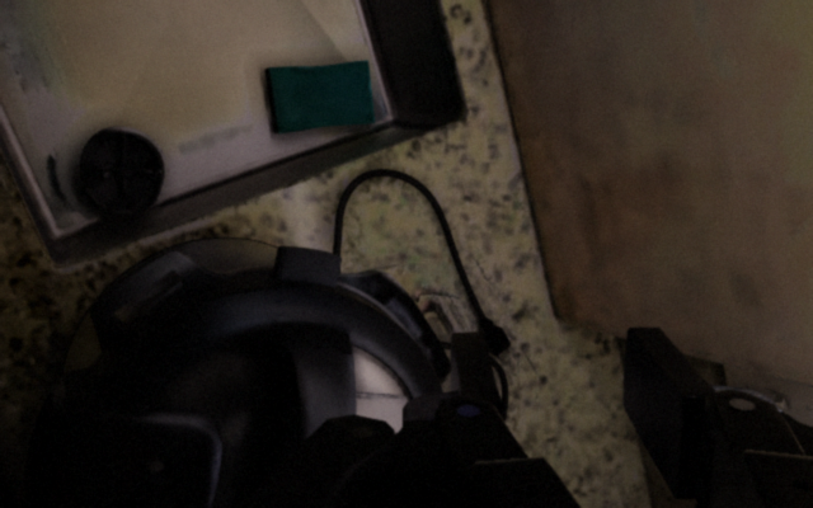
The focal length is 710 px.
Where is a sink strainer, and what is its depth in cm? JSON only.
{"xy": [116, 180], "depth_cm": 68.8}
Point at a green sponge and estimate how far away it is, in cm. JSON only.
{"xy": [328, 97], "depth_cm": 76.1}
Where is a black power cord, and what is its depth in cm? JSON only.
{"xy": [497, 344], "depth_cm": 72.6}
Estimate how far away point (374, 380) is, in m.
0.413
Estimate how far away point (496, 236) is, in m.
0.728
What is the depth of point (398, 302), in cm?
46.8
